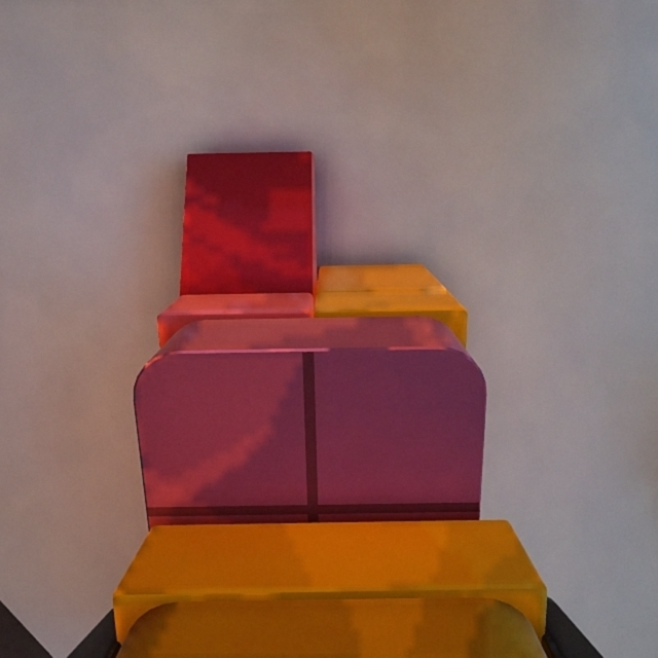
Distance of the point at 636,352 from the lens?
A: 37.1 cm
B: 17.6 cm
B
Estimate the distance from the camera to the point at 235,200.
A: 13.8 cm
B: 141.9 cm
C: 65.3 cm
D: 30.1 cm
A
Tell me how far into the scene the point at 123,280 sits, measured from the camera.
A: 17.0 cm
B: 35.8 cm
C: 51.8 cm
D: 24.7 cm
A
